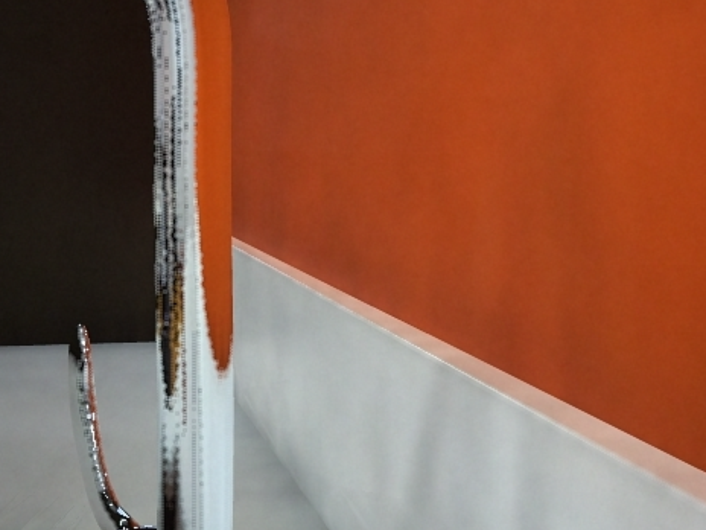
Q: Under 180 mm from the camera, the faucet handle at <120, 529>? Format: JSON
A: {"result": false}
Q: Looking at this photo, what's the depth of the faucet spout at <189, 224>? Give it in millimetres. Format: JSON
A: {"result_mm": 232}
Q: What's farther from the viewpoint: pixel <683, 130> or pixel <484, 503>? Format: JSON
A: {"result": "pixel <484, 503>"}
Q: What's the spatial distance between pixel <434, 326> and pixel <52, 220>? Give it in millimetres. Format: JSON
A: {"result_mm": 638}
Q: Which one's nearer, pixel <650, 413> or pixel <434, 326>? Format: JSON
A: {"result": "pixel <650, 413>"}
Q: Depth estimate for pixel <607, 419>, please. Give it in millimetres. Format: JSON
A: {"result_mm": 271}
Q: How much distance separates the camera from pixel <52, 220>? Give it in millimetres. Format: JSON
A: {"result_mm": 967}
